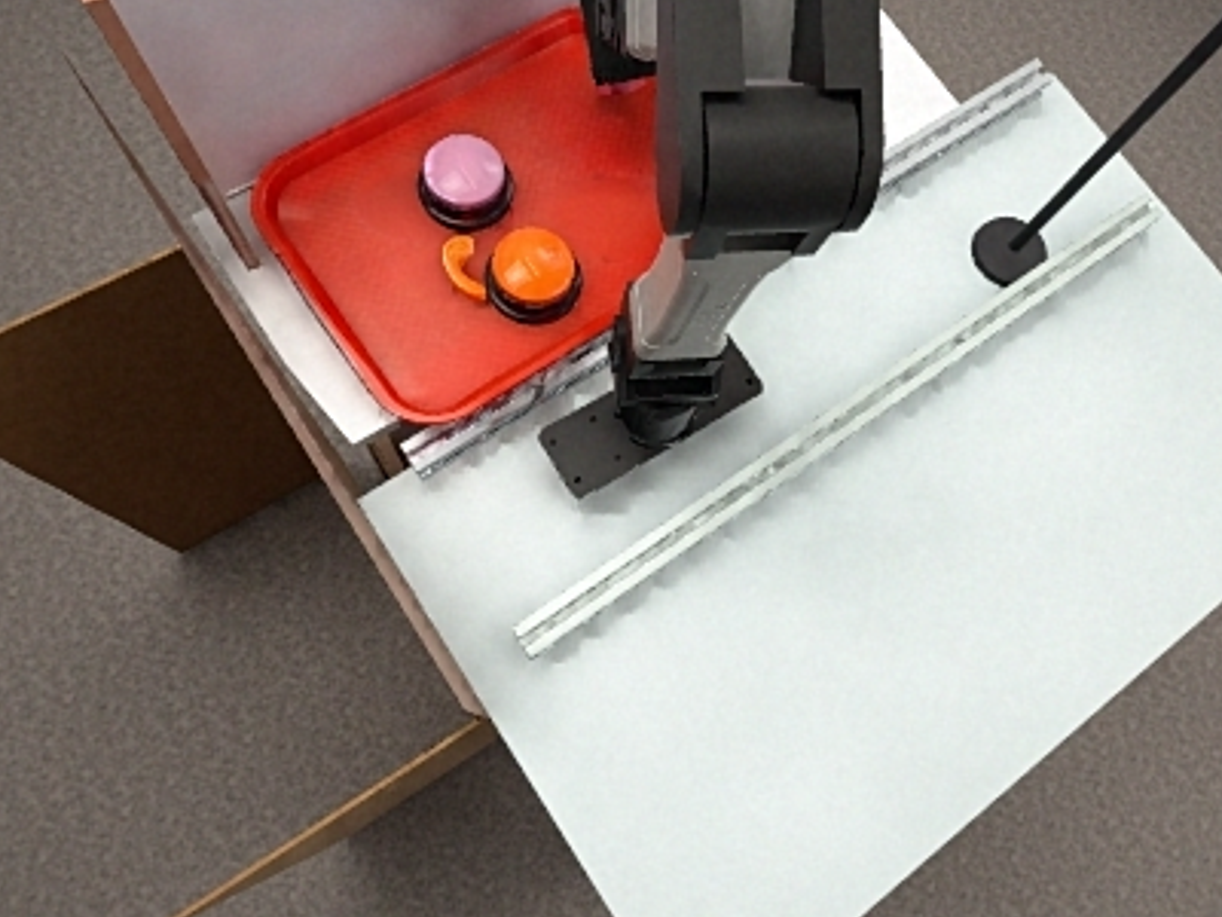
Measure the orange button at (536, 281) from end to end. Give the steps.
Physical size ≈ 8.3 cm
Endpoints: (498, 243), (567, 312)
Size in the image = √((567 - 498)² + (312 - 243)²) = 98 px
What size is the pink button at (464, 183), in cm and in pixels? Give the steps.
Physical size ≈ 8.4 cm
Endpoints: (464, 135), (464, 232)
Size in the image = 232 - 135 = 97 px
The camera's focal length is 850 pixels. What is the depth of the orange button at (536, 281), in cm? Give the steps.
Depth = focal length × physical size / size in the image = 850 × 8.3 / 98 = 72.0 cm
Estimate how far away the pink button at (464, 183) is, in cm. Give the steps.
Depth = focal length × physical size / size in the image = 850 × 8.4 / 97 = 73.6 cm
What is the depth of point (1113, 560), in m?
0.808
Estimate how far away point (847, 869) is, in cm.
71.2
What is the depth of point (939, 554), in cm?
79.0
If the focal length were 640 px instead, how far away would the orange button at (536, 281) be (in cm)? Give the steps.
Depth = focal length × physical size / size in the image = 640 × 8.3 / 98 = 54.2 cm
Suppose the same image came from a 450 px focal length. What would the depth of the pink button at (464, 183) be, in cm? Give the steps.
Depth = focal length × physical size / size in the image = 450 × 8.4 / 97 = 39.0 cm
